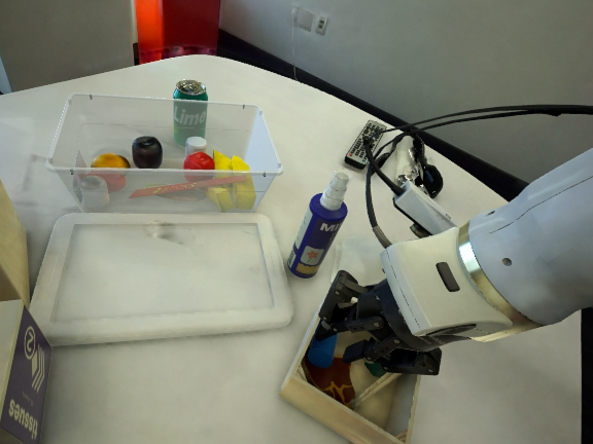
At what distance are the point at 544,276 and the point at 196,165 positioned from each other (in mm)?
491

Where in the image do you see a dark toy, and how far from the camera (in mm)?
[144, 147], 567 mm

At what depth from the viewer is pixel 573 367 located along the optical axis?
56.0 centimetres

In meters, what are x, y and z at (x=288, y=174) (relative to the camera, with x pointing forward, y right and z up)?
(0.709, -0.018, 0.098)

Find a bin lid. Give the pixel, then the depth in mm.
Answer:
(239,285), 489 mm

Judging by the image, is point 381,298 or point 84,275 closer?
point 381,298

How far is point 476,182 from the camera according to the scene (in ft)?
2.83

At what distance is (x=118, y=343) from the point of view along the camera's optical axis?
1.303 feet

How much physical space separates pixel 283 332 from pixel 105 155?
0.43 metres

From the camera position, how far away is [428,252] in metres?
0.26

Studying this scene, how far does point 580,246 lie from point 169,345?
40.0cm

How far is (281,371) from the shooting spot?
43.1cm

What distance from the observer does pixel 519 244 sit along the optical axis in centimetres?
23.3

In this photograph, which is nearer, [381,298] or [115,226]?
[381,298]

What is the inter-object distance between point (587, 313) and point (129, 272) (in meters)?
2.09

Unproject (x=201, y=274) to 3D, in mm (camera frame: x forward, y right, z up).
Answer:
(484, -138, -77)

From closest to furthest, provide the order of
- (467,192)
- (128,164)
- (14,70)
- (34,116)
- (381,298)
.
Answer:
(381,298) → (128,164) → (34,116) → (467,192) → (14,70)

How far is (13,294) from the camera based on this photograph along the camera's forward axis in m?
0.35

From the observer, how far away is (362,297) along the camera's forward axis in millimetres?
344
